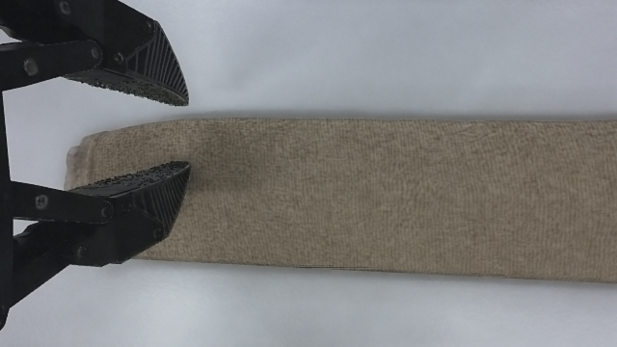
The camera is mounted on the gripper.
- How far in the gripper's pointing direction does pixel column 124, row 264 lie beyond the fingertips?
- I'd say 1.1 cm.
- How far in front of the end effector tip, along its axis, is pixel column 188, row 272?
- 1.1 cm forward.
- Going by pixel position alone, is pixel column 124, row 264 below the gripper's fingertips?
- Yes.
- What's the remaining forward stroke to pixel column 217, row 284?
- 1.0 cm forward.
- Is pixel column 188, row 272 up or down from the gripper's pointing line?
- Move down.
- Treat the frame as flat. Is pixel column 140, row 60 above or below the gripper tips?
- Pixel column 140, row 60 appears above the gripper tips in the frame.
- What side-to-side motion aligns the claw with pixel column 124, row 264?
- Best guess: 4.7 cm to the left.
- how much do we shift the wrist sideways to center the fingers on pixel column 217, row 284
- It's 1.4 cm to the right.
